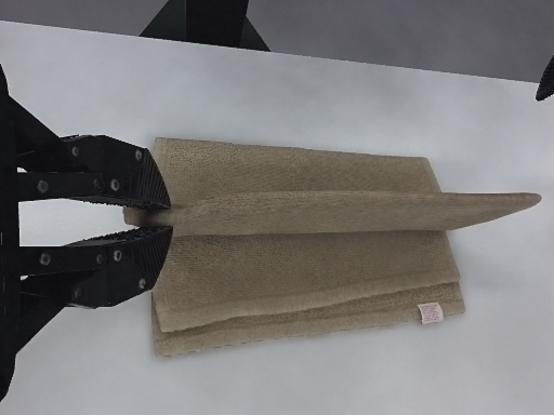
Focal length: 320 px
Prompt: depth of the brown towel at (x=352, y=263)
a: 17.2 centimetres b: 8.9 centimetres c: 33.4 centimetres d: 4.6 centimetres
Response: c

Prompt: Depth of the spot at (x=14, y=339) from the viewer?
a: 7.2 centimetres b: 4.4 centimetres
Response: a

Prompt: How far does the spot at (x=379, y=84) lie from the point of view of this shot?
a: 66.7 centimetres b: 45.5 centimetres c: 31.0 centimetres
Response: b

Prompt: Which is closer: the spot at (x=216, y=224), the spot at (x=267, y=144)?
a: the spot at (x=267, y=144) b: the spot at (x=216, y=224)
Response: b

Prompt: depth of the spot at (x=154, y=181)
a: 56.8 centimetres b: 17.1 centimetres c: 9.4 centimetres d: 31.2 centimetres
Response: b

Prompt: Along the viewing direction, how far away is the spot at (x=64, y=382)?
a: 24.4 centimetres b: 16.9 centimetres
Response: a

